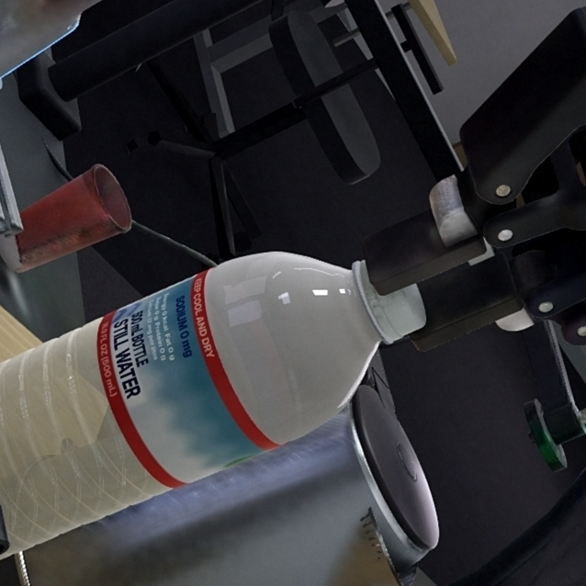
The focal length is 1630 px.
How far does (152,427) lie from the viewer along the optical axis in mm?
521

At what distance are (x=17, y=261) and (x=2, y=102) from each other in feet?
0.593

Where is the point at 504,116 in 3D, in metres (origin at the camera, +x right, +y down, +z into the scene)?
(0.062, -0.052, 0.480)

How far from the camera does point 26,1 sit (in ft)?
3.210

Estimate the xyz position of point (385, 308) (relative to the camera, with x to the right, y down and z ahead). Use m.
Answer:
(0.029, 0.005, 0.518)

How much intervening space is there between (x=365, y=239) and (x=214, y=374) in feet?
0.213

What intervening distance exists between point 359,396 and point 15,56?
428 millimetres

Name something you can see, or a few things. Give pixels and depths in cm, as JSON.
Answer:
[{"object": "water bottle", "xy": [297, 360], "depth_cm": 51.2}, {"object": "red cup", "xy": [50, 236], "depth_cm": 114.0}]

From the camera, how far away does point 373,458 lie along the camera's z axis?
68.6 cm

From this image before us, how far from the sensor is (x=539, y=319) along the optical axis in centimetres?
53.5

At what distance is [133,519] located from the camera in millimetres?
694

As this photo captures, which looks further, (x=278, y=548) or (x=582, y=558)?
(x=582, y=558)

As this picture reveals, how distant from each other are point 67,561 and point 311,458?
0.113 metres

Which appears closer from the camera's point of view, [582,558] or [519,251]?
[519,251]

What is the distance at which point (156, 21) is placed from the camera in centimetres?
131.0

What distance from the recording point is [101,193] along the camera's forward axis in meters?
1.174

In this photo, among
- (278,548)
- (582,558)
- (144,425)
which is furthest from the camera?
(582,558)

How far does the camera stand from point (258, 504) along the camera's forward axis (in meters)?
0.685
